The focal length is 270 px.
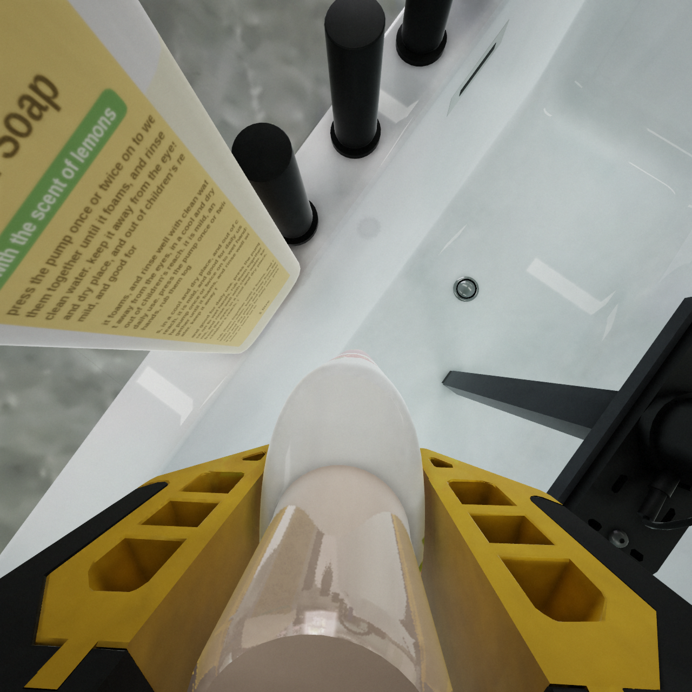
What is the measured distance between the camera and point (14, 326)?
0.07m

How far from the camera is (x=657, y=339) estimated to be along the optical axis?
22.4 centimetres

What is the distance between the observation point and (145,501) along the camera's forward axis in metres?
0.06

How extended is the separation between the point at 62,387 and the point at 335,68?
1136 millimetres

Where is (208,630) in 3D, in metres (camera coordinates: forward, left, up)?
(0.047, 0.024, -0.049)

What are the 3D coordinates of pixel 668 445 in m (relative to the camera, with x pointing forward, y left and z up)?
(0.184, -0.217, -0.067)

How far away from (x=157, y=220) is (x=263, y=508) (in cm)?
9.5

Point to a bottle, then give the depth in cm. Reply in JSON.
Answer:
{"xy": [321, 431], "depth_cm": 6.1}

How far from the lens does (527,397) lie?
1.164 feet

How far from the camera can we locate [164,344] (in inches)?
5.35

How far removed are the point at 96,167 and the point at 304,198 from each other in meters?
0.15

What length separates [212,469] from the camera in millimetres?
71

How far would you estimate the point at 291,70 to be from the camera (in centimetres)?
86.1

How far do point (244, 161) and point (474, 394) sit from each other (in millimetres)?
489

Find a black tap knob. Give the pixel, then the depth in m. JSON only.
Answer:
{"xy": [352, 20], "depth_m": 0.164}

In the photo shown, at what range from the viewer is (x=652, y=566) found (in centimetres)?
19.7

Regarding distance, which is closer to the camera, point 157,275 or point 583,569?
point 583,569

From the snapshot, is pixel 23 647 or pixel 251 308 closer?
pixel 23 647

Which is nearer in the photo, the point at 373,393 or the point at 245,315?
the point at 373,393
